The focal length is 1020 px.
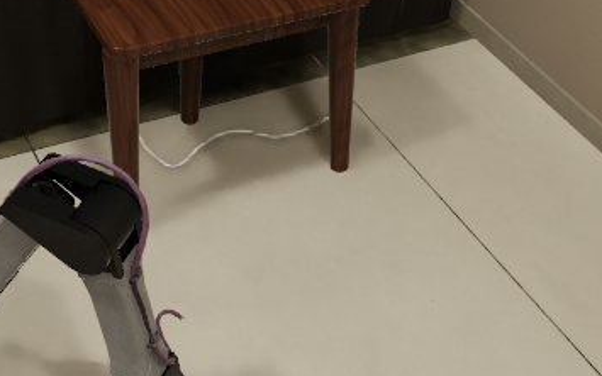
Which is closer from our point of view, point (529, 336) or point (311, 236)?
point (529, 336)

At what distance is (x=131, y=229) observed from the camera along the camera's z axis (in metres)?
1.10

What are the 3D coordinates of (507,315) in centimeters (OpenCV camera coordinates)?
(32.5, 20.1, 159.4)

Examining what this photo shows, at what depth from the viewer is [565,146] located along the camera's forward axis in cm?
193.1

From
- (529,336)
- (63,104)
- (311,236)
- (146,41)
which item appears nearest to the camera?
(146,41)

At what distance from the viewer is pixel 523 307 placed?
161.0 cm

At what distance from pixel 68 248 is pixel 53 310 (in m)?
0.51

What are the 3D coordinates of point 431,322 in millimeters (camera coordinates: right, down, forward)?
(202, 209, 1572)

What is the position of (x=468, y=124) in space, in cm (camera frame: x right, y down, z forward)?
(32.2, -12.2, 196.1)

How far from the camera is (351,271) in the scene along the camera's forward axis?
5.390 ft

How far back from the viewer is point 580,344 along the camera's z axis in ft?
5.12

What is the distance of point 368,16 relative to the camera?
208.3cm

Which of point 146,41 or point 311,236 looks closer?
point 146,41

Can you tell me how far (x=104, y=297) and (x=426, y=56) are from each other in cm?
117.8

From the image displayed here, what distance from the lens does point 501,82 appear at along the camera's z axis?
2075mm

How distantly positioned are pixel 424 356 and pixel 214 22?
58.6 centimetres

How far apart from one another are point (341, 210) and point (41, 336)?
54.7 cm

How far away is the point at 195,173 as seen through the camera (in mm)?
1797

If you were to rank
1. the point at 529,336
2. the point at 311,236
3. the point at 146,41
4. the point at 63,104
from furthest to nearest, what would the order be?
the point at 63,104, the point at 311,236, the point at 529,336, the point at 146,41

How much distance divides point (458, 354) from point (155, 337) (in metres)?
0.54

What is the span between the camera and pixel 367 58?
210.5 centimetres

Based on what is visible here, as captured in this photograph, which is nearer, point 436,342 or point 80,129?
point 436,342

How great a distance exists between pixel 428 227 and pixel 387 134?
25.6 cm
